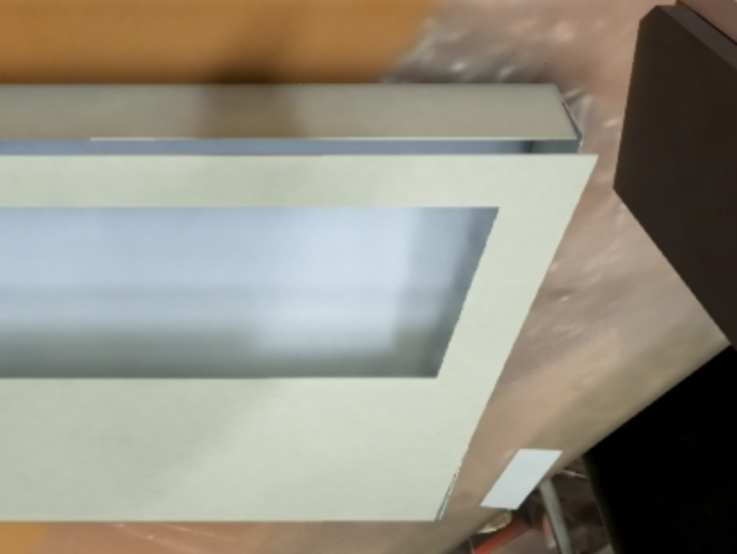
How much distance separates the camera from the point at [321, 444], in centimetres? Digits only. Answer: 22.8
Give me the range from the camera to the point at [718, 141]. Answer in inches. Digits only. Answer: 2.8
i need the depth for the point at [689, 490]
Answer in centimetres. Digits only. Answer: 60.1
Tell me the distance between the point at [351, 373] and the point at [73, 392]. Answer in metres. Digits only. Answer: 0.066
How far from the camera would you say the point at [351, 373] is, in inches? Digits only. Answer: 9.3
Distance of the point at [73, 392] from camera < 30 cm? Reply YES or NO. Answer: YES.
